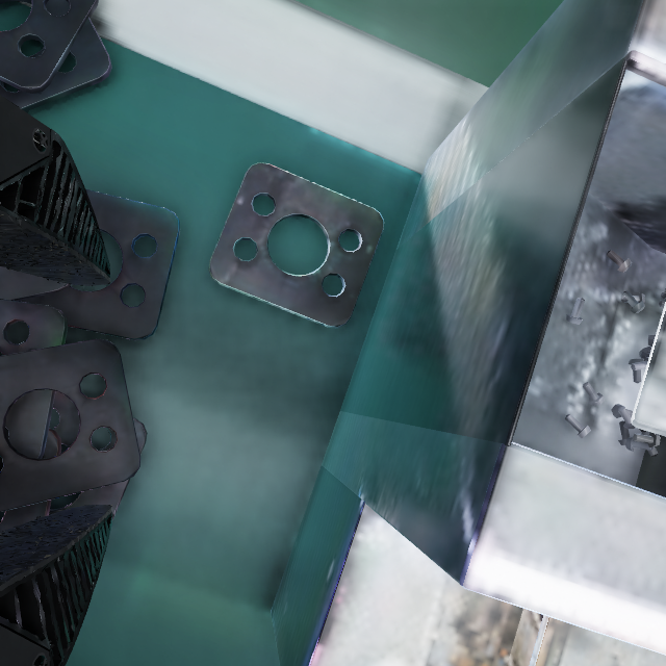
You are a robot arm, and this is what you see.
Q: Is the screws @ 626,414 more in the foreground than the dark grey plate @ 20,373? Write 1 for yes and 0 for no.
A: 1
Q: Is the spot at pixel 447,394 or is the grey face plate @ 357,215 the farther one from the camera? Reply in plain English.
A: Looks like the grey face plate @ 357,215.
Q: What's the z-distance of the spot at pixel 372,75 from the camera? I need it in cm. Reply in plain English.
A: About 26 cm from the camera.
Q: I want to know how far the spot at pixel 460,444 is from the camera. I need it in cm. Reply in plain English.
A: 12 cm or so.
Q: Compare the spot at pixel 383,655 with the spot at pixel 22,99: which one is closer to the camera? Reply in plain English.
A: The closer one is the spot at pixel 383,655.
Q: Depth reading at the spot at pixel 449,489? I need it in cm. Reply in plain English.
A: The spot at pixel 449,489 sits about 11 cm away.
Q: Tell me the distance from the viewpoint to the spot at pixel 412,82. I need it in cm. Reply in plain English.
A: It's about 26 cm away.
